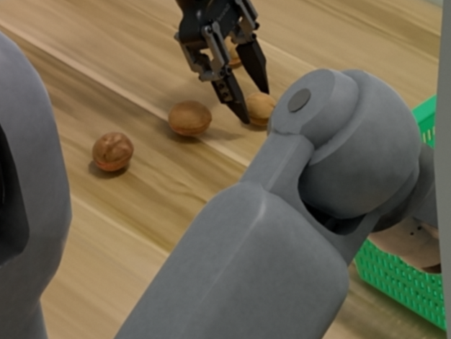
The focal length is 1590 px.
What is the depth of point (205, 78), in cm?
150.3
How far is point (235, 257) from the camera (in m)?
0.966
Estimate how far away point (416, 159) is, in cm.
102.9
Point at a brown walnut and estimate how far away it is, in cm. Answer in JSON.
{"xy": [189, 114], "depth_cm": 153.8}
